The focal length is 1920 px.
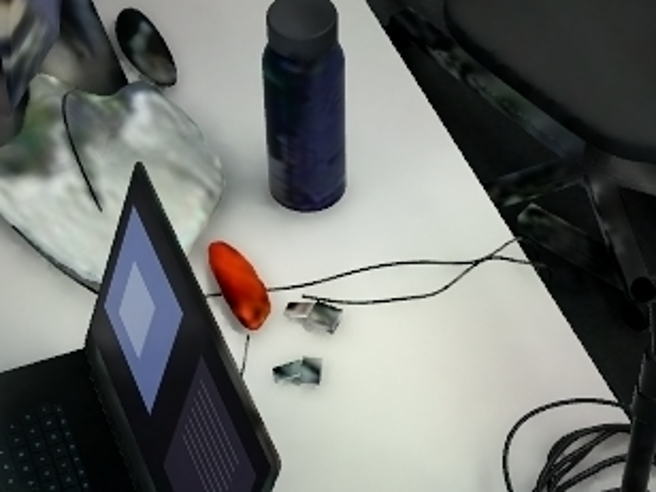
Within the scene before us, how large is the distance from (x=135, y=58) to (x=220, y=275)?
38.8 cm

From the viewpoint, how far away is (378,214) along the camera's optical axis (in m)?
2.249

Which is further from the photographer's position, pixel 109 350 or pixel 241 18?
pixel 241 18

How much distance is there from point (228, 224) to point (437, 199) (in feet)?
0.814

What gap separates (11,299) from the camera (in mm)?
2165

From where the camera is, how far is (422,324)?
7.015ft

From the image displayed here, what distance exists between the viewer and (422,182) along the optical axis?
89.89 inches

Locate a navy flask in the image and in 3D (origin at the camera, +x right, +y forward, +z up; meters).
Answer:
[320,177], at (-0.009, 2.207, 0.078)

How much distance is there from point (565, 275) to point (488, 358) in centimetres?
109.3

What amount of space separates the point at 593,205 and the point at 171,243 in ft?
4.658

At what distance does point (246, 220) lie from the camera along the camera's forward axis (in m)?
2.244

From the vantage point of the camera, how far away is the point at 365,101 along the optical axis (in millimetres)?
2375

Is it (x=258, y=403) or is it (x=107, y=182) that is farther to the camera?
(x=107, y=182)

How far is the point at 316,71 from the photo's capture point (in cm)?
209.1

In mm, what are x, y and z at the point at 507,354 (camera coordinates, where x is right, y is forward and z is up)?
(197, 2110, -119)

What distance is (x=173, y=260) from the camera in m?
1.840

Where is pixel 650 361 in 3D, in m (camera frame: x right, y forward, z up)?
(0.278, 1.669, -0.099)
